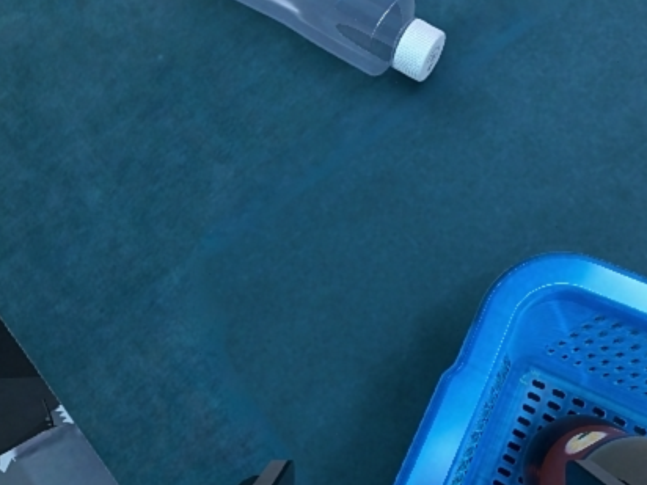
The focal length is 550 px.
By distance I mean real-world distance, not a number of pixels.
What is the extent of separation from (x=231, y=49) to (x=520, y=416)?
29.7 cm

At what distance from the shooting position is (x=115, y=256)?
362mm

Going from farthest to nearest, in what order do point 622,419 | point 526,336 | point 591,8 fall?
point 591,8 > point 622,419 > point 526,336

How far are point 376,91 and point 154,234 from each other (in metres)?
0.17

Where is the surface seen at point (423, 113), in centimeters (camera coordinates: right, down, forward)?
(6.4, -8.3, 35.1)

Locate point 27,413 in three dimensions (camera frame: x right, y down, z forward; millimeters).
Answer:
(-329, 192, 654)

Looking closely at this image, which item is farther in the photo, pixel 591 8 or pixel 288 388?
pixel 591 8

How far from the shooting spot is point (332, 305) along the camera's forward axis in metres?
0.33

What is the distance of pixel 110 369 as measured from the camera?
34.6 cm

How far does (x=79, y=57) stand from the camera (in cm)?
39.7

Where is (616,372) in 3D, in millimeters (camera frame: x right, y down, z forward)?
(152, 68, 271)

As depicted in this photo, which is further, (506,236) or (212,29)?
(212,29)

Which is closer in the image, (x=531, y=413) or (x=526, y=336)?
(x=526, y=336)

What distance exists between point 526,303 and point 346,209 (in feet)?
0.50

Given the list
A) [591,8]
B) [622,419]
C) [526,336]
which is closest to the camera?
[526,336]

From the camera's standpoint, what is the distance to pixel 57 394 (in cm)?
34.9

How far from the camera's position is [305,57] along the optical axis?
1.221 ft

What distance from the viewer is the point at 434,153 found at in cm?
34.4

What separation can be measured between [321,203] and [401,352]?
105 mm

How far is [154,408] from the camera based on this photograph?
1.106ft

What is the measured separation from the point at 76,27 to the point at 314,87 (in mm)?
173

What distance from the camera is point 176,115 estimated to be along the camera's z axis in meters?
0.38

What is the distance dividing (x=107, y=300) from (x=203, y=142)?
11.6 centimetres
